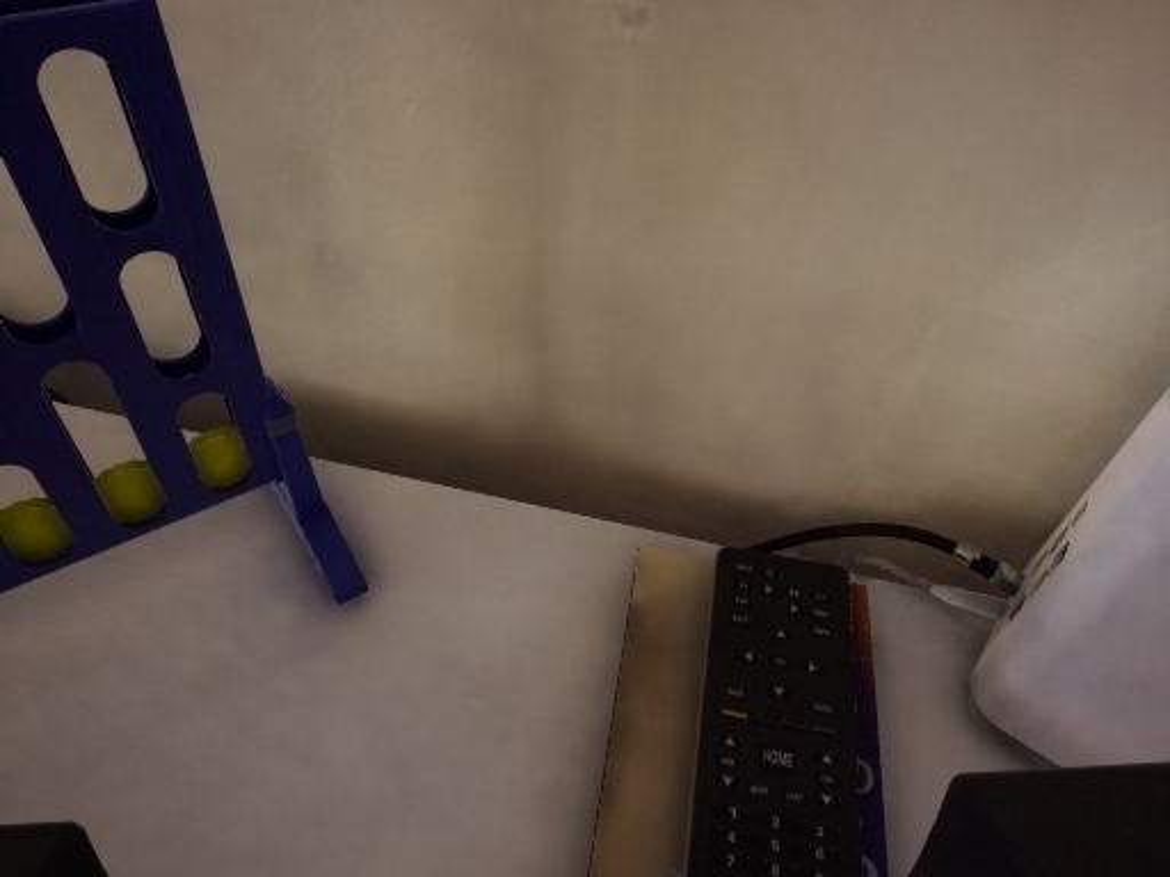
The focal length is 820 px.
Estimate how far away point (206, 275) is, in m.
0.28
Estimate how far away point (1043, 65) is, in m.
0.27
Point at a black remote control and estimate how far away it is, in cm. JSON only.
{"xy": [748, 768], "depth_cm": 28.6}
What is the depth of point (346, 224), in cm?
39.8
